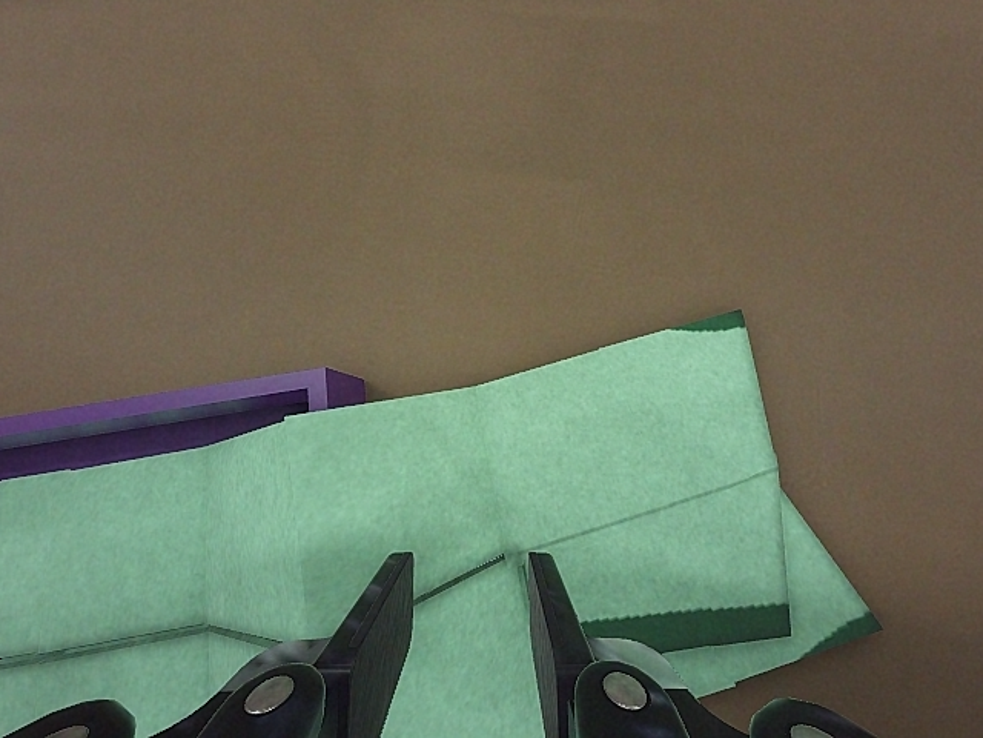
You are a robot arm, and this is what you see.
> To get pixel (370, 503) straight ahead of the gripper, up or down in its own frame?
Go up.
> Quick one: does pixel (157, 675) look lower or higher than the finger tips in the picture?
In the picture, pixel (157, 675) appears lower than the finger tips.
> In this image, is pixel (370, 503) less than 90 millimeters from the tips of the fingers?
yes
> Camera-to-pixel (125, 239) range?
It's roughly 186 millimeters from the lens.
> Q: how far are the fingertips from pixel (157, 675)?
That's about 170 millimeters.
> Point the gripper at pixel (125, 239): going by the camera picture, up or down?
Up, as the camera sees it.
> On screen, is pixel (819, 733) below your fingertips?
Yes.
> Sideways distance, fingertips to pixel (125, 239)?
221 millimeters left, roughly.
